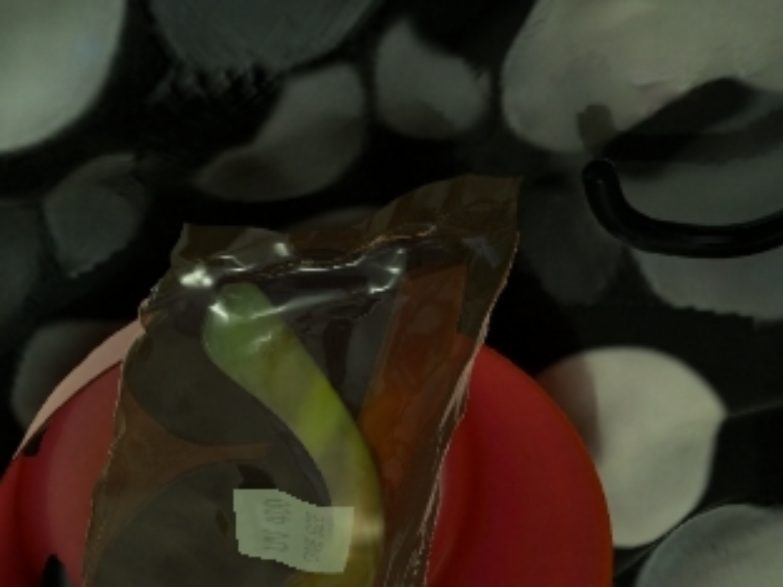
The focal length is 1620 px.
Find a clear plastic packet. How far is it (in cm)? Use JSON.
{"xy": [304, 432], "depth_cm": 25.2}
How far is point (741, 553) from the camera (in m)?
0.338
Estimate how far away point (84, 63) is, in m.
0.251
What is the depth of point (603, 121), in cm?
27.6
